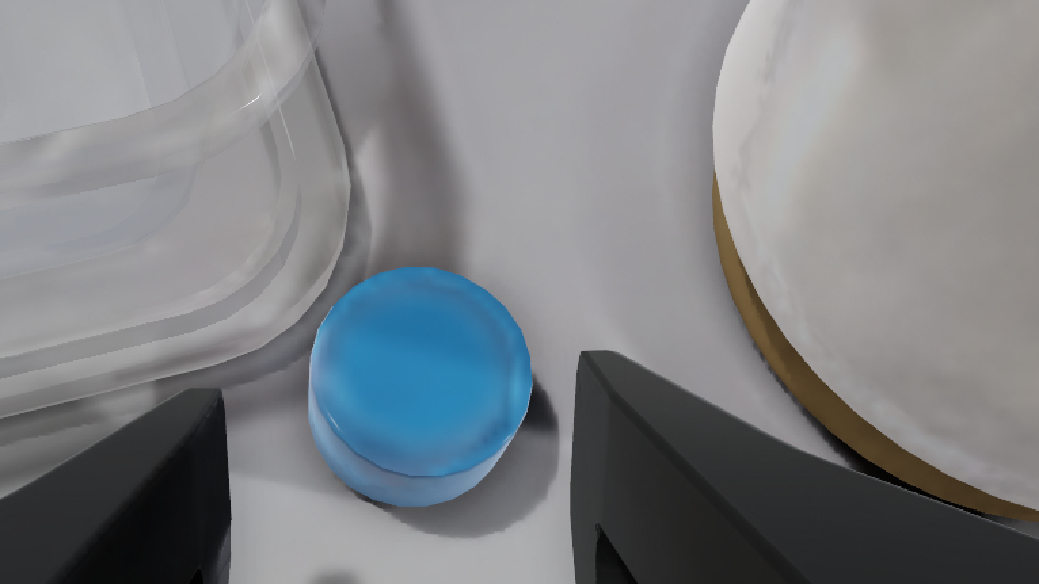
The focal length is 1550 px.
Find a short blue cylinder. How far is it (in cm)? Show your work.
Pixel: (402, 344)
Endpoints: (356, 490), (472, 281)
Apparent span = √((472 - 356)² + (490 - 281)²) = 239 px
Actual span ≈ 2.1 cm
Distance from the camera = focal length × actual span / apparent span = 1550 × 2.1 / 239 = 13.6 cm
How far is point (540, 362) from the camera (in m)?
0.150
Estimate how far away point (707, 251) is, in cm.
15.7
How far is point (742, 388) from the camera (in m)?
0.151
